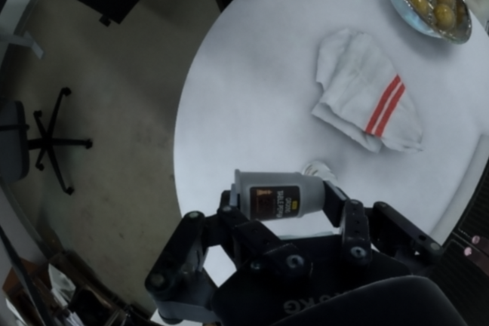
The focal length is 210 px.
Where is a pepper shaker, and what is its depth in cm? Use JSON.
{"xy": [262, 201], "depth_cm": 14.3}
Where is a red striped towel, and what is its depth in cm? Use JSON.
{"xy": [352, 108], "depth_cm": 25.4}
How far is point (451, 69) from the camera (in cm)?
23.8
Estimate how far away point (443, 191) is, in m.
0.29
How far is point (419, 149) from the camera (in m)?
0.20
